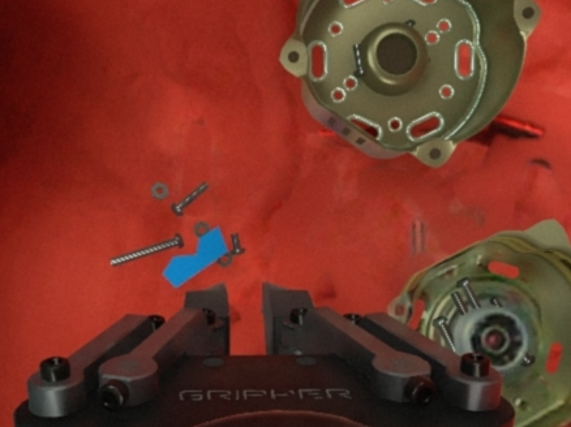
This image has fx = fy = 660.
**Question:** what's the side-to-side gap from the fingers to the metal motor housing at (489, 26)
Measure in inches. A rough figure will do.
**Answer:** Approximately 4 inches to the right.

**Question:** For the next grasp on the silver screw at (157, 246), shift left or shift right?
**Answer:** It's left for the silver screw at (157, 246).

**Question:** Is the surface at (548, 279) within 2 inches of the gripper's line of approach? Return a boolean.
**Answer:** False

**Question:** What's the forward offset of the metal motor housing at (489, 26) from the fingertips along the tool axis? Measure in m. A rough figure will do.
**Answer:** Around 0.04 metres to go.

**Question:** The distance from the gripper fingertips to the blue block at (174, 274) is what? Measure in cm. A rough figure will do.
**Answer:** Distance is 3 centimetres.

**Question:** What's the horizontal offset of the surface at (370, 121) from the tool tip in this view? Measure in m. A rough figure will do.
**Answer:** My estimate is 0.05 metres to the right.

